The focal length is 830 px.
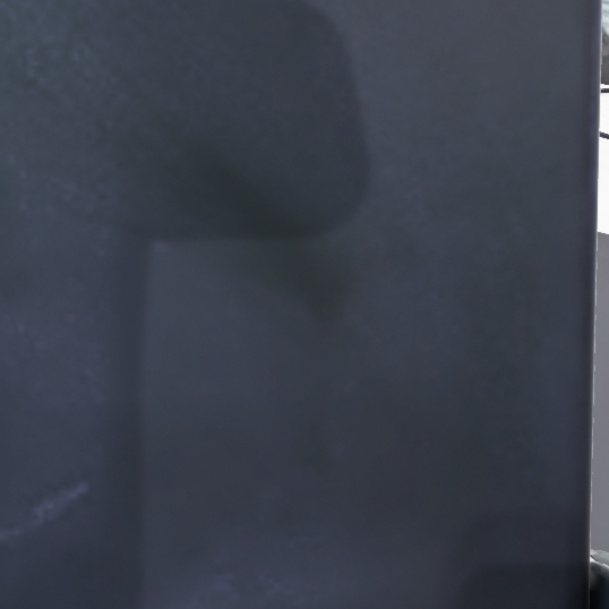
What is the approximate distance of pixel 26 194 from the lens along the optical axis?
89 millimetres

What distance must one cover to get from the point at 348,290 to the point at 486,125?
2.3 cm

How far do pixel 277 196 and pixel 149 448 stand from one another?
0.102 ft

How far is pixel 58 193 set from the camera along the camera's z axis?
8.9 cm

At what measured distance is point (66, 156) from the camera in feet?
0.29

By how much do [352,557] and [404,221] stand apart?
0.04 meters

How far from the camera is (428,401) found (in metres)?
0.09

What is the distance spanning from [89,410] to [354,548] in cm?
3.3

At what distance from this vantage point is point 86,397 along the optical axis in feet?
0.30

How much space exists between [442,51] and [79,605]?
0.239 ft

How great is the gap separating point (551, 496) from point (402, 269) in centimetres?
3.0

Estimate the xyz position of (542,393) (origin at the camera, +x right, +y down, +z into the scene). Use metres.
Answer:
(0.026, 0.010, 0.092)

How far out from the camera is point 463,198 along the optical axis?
8.9 cm

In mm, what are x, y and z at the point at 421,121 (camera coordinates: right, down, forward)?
(13, -20, 88)

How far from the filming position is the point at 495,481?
0.09 metres

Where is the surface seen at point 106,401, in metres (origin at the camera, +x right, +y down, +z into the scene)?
(-0.022, 0.011, 0.092)

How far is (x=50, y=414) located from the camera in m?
0.09

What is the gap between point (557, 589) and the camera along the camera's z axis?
0.310ft
